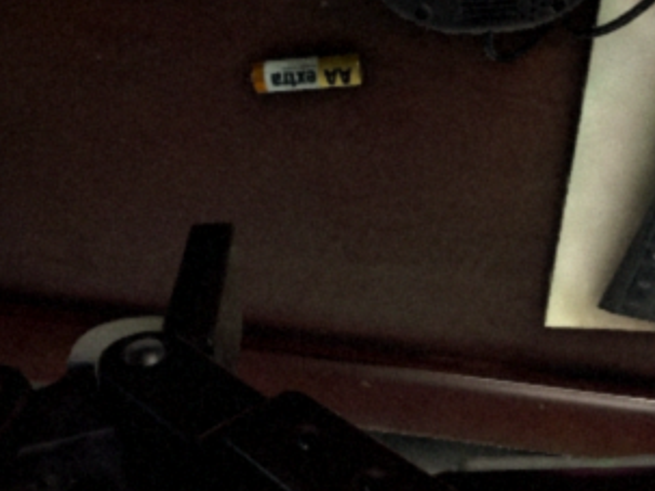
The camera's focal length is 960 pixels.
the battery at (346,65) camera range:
43.0 cm
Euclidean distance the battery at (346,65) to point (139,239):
15.0 cm
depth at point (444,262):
49.3 cm
